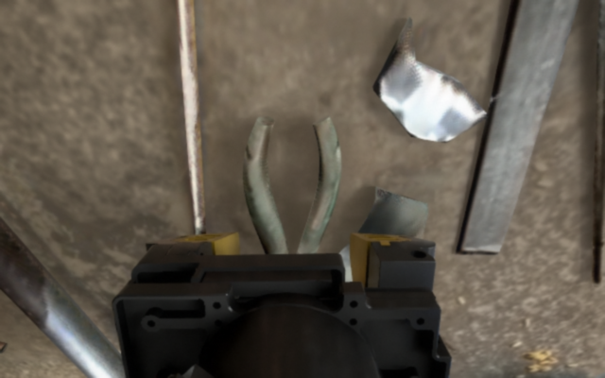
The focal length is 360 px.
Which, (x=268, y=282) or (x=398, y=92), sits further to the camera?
(x=398, y=92)

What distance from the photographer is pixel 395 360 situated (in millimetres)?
117

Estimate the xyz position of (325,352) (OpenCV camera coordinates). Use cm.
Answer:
(0.6, 4.1, 9.1)

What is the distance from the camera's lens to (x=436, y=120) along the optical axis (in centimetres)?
18.8

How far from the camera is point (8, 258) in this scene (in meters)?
0.217

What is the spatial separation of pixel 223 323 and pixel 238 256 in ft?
0.075

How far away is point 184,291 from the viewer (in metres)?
0.107

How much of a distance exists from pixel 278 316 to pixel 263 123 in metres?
0.109

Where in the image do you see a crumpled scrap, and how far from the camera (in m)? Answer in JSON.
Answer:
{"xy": [444, 108], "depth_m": 0.185}

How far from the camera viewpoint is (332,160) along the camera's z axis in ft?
0.631

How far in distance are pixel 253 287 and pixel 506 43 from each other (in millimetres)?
165

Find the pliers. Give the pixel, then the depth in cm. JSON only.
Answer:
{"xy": [270, 245], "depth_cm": 21.8}

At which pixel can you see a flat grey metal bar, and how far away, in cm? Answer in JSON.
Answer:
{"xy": [510, 110], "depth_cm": 19.3}

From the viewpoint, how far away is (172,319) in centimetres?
10.8

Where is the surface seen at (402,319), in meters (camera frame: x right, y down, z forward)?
(0.031, 0.040, 0.113)

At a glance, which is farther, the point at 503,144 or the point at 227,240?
the point at 503,144

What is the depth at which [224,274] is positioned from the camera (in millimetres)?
115

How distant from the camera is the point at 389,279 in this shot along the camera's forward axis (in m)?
0.132

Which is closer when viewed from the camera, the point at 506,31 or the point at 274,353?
the point at 274,353

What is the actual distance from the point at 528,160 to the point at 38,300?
0.307 m
